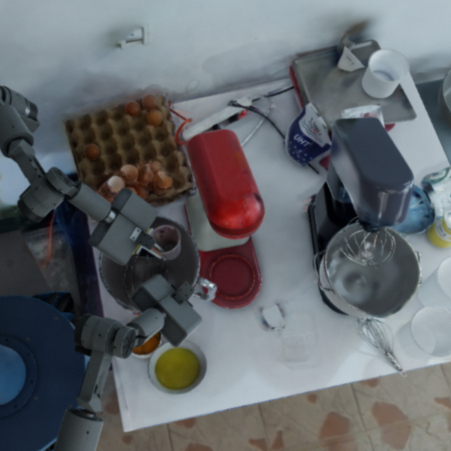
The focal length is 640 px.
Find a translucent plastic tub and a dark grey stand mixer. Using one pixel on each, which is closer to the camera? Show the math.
Translucent plastic tub: at (419, 332), depth ≈ 157.1 cm
Dark grey stand mixer: at (355, 162), depth ≈ 133.6 cm
Comparison: 133.6 < 157.1
Closer to the camera: dark grey stand mixer
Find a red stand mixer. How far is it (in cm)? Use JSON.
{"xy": [231, 257], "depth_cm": 164.0}
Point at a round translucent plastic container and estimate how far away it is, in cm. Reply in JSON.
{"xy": [445, 282], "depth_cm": 160.8}
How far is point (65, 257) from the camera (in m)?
2.491
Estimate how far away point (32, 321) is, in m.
2.139
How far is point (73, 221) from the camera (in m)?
2.209
